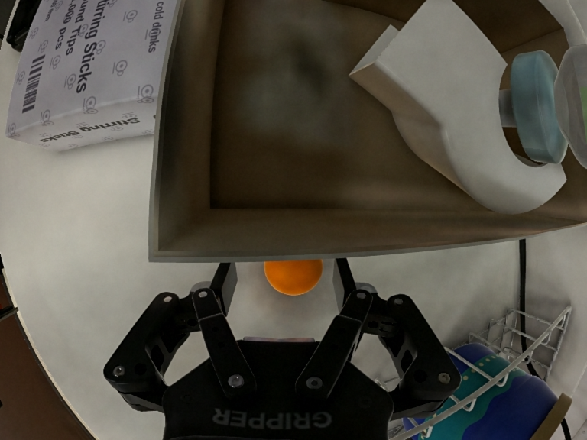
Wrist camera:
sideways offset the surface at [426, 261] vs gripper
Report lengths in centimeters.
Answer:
right by 13.3 centimeters
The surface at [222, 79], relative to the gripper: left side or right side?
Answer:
left
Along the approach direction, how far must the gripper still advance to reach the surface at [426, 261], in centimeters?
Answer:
roughly 3.8 centimeters
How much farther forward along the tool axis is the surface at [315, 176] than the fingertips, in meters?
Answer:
roughly 0.039 meters
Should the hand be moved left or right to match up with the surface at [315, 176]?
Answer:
right
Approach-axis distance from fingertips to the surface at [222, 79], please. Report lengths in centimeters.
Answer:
roughly 4.9 centimeters
